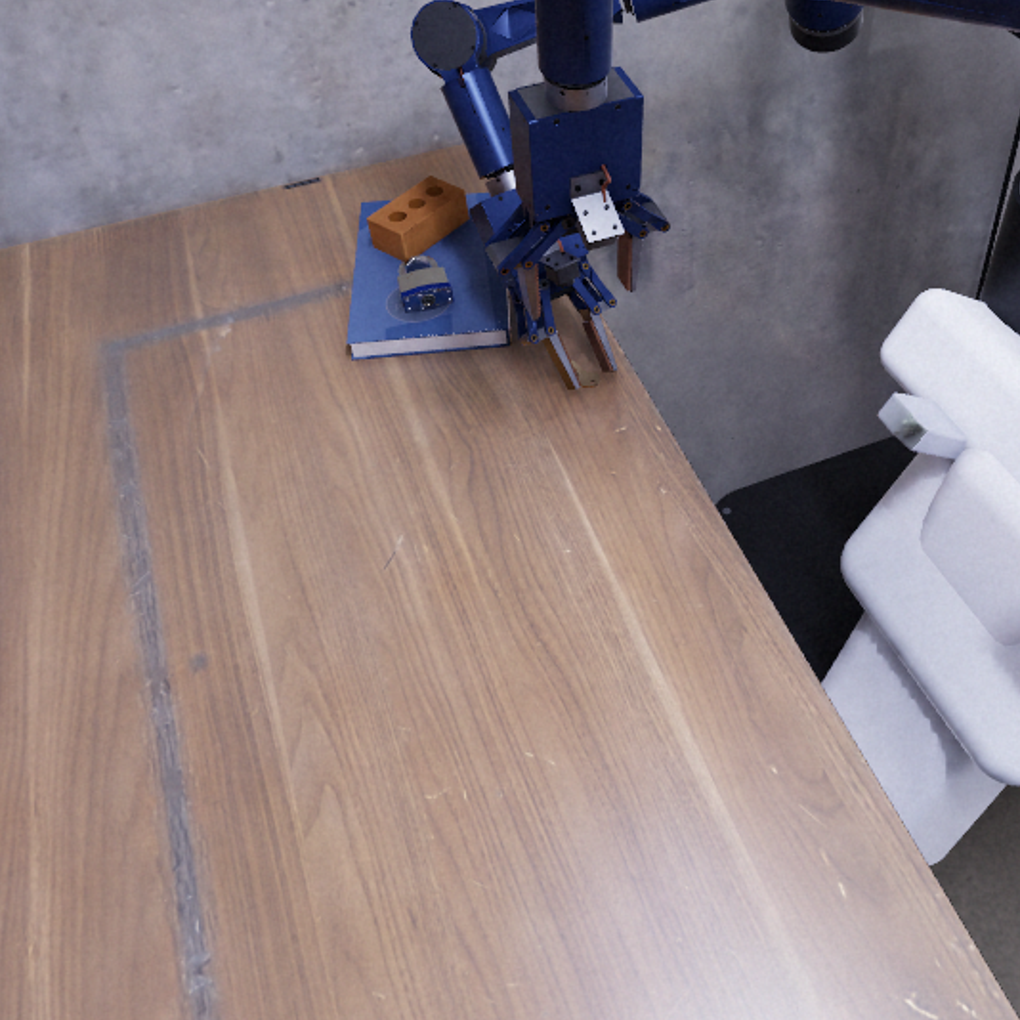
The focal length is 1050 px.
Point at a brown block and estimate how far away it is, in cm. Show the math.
Position in the image: (409, 214)
Opposite edges: (375, 248), (463, 189)
Span in the image = √((463 − 375)² + (248 − 189)²) = 106 px
Real span ≈ 11.6 cm
Distance from the camera = focal length × real span ÷ span in the image = 1050 × 11.6 ÷ 106 = 114.9 cm
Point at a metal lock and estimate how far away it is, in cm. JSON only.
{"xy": [426, 287], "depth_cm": 105.4}
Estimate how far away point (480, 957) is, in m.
0.674
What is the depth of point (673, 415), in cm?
183.1
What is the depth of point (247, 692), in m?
0.806
